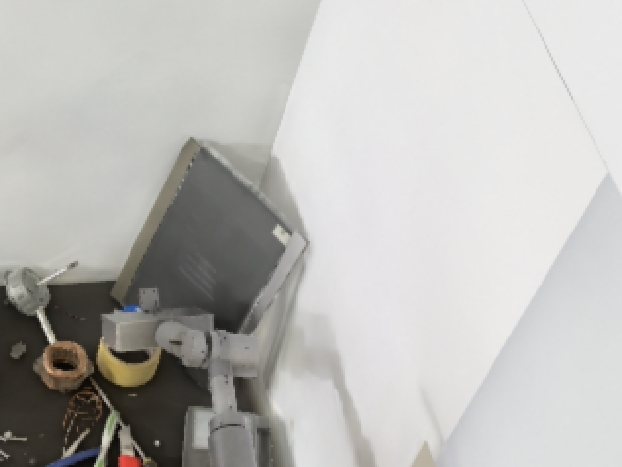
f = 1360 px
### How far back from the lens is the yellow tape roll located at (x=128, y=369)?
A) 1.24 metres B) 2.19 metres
B

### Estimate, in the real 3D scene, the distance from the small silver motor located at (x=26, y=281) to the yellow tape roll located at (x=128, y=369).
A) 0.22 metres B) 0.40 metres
A

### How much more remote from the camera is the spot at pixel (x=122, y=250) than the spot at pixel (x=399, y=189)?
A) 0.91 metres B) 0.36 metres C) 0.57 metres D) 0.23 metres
C

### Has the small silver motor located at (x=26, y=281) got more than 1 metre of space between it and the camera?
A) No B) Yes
B

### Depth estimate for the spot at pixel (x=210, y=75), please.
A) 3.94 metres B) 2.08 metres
B

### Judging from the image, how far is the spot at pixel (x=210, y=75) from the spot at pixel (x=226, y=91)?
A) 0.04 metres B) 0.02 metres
A

